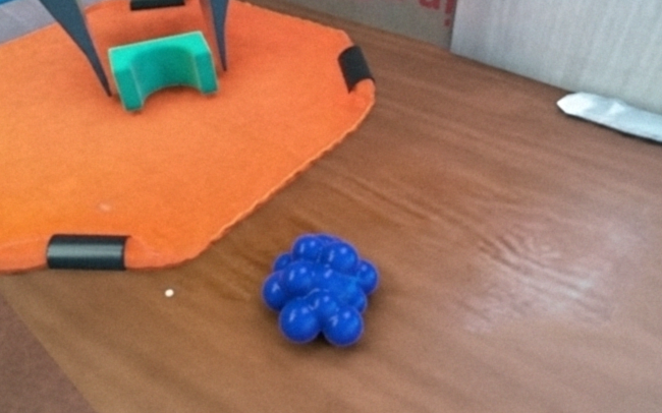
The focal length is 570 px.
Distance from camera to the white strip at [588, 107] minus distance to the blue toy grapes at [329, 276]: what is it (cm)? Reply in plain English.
Roughly 11.7 cm farther from the camera.
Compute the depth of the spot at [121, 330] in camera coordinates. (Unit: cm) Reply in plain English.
That's 24.4 cm.
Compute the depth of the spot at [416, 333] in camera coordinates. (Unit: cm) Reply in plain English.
Roughly 23.6 cm from the viewpoint.
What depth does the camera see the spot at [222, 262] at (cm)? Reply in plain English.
It's roughly 27.0 cm from the lens.
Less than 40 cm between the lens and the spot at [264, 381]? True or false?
True
